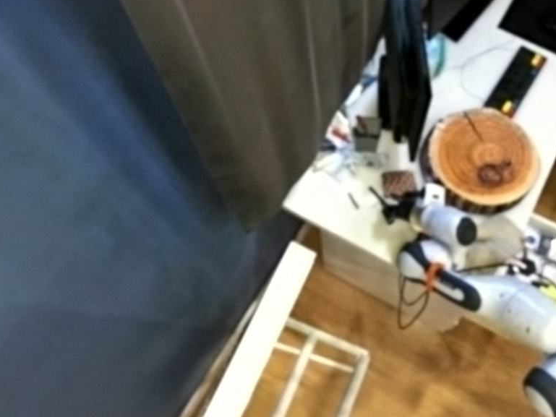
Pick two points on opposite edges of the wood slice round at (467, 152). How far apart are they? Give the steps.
Actual span ≈ 35.1 cm
Endpoints: (432, 126), (525, 196)
Apparent span = √((525 - 432)² + (196 - 126)²) = 116 px
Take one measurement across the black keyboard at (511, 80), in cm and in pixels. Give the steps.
Actual span ≈ 10.3 cm
Endpoints: (502, 74), (528, 90)
Apparent span = √((528 - 502)² + (90 - 74)²) = 31 px
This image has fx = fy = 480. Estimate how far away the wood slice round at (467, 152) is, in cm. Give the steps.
Depth = focal length · actual span / apparent span = 480 · 35.1 / 116 = 145.2 cm
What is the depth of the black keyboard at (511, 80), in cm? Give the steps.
Depth = focal length · actual span / apparent span = 480 · 10.3 / 31 = 159.5 cm
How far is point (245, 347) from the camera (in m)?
0.459
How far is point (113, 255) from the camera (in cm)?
96.6
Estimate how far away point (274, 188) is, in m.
1.227
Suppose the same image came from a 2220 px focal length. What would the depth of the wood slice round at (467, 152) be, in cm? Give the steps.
Depth = focal length · actual span / apparent span = 2220 · 35.1 / 116 = 671.7 cm
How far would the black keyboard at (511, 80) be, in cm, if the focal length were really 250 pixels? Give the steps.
Depth = focal length · actual span / apparent span = 250 · 10.3 / 31 = 83.1 cm
